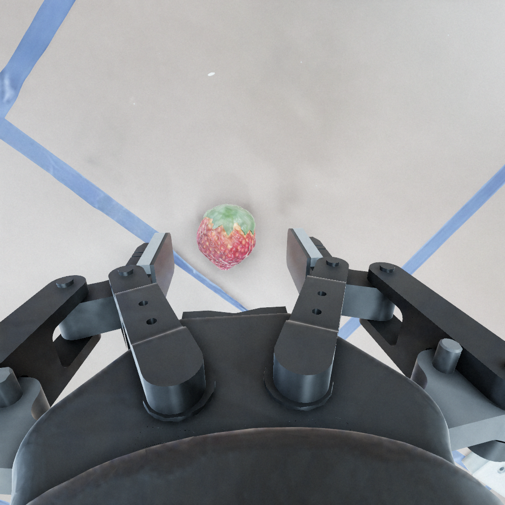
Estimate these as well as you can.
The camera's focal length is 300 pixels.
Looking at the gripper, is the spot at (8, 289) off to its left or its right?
left
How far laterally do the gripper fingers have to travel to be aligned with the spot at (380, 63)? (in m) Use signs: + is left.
-0.084
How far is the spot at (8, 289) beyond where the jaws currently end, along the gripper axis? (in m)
0.024
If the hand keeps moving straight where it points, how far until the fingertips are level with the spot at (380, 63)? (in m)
0.042
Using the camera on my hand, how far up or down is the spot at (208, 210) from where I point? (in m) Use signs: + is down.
-0.016
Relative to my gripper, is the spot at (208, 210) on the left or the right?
left
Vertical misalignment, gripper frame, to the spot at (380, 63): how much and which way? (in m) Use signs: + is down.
-0.087
